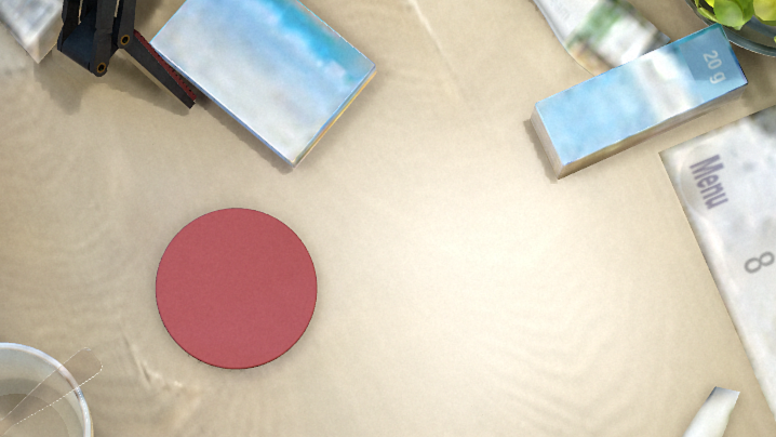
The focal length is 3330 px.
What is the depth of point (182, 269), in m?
1.83
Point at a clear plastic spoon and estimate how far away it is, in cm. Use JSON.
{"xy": [64, 378], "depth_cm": 168.4}
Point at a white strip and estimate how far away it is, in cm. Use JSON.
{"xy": [708, 423], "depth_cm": 182.7}
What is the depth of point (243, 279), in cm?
182.9
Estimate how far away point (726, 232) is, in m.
1.85
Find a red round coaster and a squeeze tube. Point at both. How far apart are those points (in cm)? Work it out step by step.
Red round coaster: at (221, 281), depth ≈ 182.8 cm
Squeeze tube: at (27, 20), depth ≈ 184.4 cm
Gap across the image ≈ 18.0 cm
Depth gap = 184.4 - 182.8 = 1.6 cm
Distance = √(gap across the image² + depth gap²) = √(18.0² + 1.6²) = 18.1 cm
